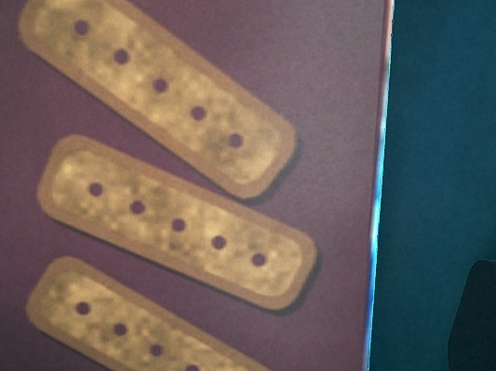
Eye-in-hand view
Operator: What distance separates the point at column 480, row 112 from the camera? Roughly is fine.
Robot: Approximately 11 cm
Operator: Shift needed to aim at the point at column 480, row 112, excluding any forward motion? Roughly is fine.
Robot: Right: 6 cm, up: 1 cm
